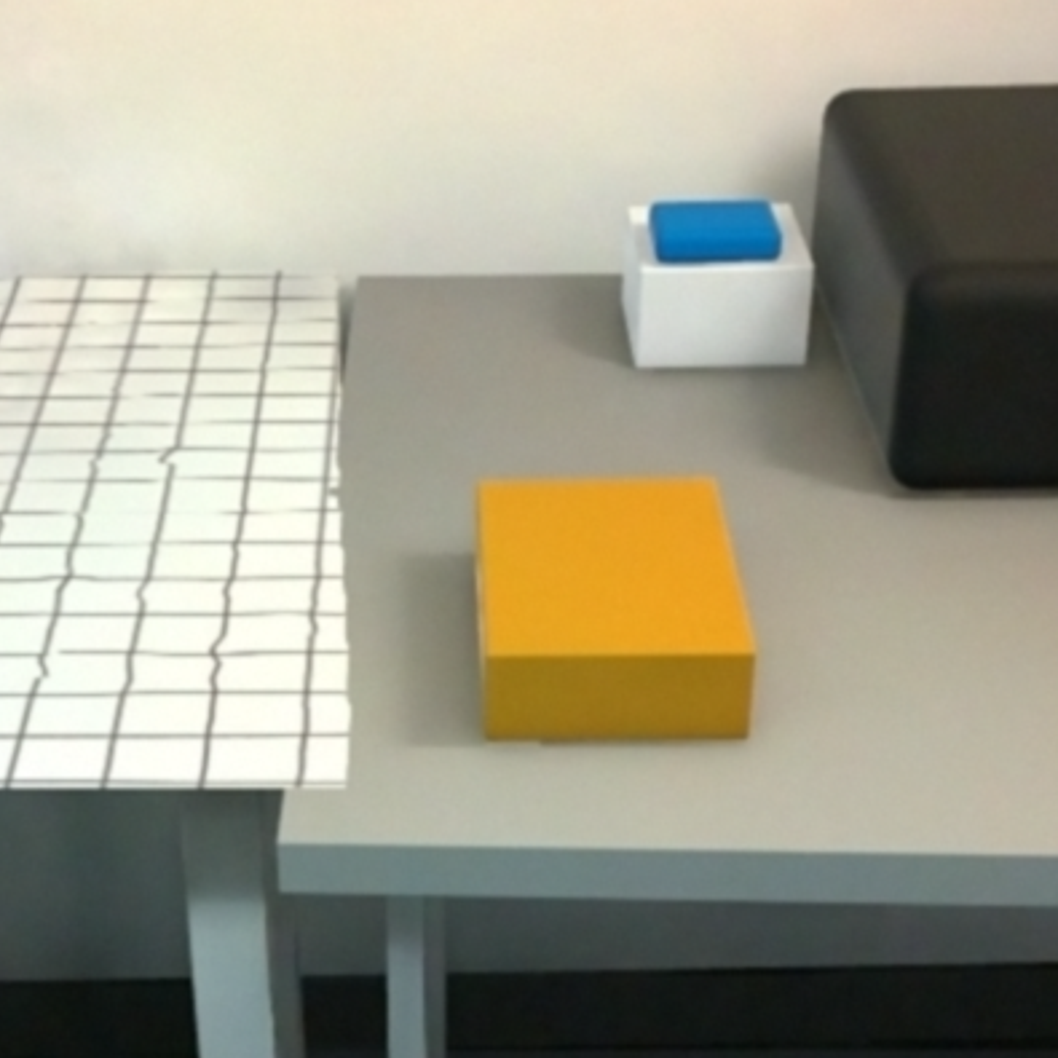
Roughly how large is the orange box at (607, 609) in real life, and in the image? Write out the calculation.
Physical size ≈ 13.1 cm
Opposite edges: (479, 611), (743, 607)
Size in the image = sqrt((743 - 479)^2 + (611 - 607)^2) = 264 px
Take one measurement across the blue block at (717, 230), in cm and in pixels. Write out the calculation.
Physical size ≈ 8.3 cm
Opposite edges: (648, 230), (781, 230)
Size in the image = 781 - 648 = 133 px
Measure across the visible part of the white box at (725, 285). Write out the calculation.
Physical size ≈ 12.7 cm
Opposite edges: (624, 288), (811, 284)
Size in the image = sqrt((811 - 624)^2 + (288 - 284)^2) = 187 px
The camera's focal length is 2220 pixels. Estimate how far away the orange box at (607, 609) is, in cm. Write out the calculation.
Depth = focal length * physical size / size in the image = 2220 * 13.1 / 264 = 110.2 cm
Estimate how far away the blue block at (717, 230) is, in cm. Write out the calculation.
Depth = focal length * physical size / size in the image = 2220 * 8.3 / 133 = 138.5 cm
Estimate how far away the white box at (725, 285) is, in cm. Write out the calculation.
Depth = focal length * physical size / size in the image = 2220 * 12.7 / 187 = 150.8 cm
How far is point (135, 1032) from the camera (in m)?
2.010
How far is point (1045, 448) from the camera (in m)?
1.260
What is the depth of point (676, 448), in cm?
135.5
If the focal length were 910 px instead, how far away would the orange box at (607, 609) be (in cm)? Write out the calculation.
Depth = focal length * physical size / size in the image = 910 * 13.1 / 264 = 45.2 cm
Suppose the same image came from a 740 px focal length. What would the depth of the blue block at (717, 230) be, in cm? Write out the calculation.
Depth = focal length * physical size / size in the image = 740 * 8.3 / 133 = 46.2 cm
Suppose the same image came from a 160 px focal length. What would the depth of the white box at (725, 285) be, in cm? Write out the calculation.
Depth = focal length * physical size / size in the image = 160 * 12.7 / 187 = 10.9 cm
